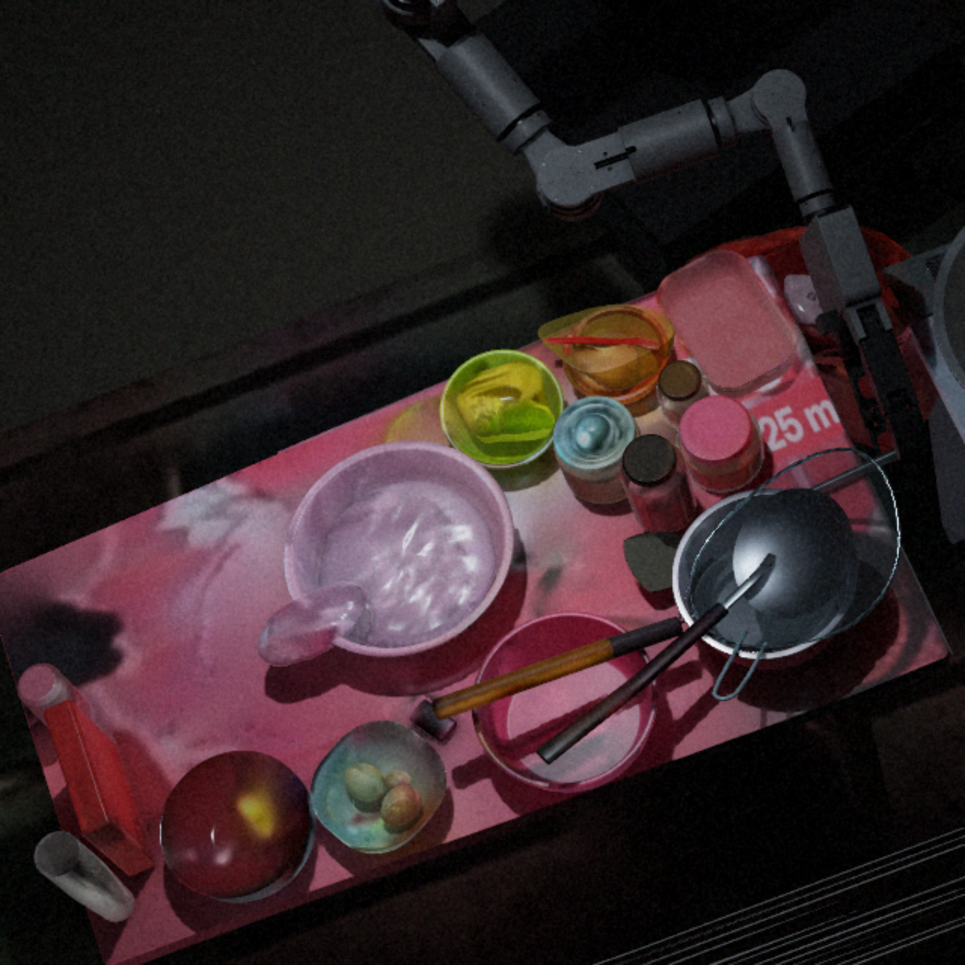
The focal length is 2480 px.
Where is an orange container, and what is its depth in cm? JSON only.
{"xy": [638, 367], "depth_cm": 299.7}
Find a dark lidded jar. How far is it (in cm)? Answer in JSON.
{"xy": [674, 511], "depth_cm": 291.3}
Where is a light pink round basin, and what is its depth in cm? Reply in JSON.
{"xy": [317, 514], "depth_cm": 301.9}
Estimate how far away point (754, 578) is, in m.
2.817
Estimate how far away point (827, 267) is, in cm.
290.6
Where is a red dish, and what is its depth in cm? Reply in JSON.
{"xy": [219, 852], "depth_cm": 287.3}
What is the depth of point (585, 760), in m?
2.859
